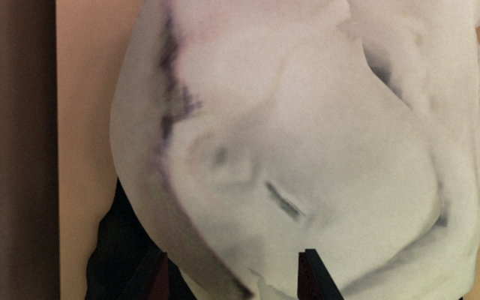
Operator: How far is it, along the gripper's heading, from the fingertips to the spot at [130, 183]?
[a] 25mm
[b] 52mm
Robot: b
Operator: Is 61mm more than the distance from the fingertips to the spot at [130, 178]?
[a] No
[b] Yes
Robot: a
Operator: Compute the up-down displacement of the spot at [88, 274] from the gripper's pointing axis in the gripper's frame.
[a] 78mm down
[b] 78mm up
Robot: a
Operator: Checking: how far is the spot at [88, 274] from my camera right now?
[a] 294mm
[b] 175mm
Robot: a
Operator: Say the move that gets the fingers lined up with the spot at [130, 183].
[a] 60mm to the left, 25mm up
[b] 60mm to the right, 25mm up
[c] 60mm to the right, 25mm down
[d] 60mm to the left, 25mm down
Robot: a
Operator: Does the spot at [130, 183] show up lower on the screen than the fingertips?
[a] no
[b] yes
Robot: a
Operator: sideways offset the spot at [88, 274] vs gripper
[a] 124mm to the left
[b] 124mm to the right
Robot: a
